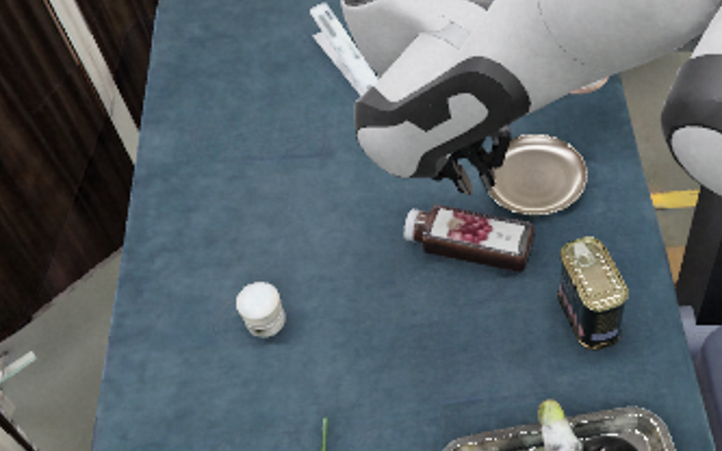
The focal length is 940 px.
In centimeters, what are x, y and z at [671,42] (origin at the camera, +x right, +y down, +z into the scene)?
(19.3, -11.4, 58.0)

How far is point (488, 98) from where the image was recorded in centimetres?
69.6

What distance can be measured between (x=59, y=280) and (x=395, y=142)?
1.243 metres

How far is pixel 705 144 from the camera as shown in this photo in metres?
0.508

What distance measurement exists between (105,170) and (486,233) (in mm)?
916

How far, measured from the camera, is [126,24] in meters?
1.788

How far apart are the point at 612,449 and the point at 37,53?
1.126 m

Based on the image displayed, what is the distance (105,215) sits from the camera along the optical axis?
188.0 cm

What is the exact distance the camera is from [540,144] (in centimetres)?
129.4

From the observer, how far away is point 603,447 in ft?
3.105

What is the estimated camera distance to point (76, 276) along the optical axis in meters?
1.917

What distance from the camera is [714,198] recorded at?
4.352 ft

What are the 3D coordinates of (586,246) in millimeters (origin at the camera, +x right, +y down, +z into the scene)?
(263, 24, 1085)

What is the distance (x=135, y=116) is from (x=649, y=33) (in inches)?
56.77

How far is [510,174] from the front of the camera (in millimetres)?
1274

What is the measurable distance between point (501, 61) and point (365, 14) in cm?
23.9

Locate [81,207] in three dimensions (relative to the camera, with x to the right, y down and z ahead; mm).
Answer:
(-532, -34, 1823)
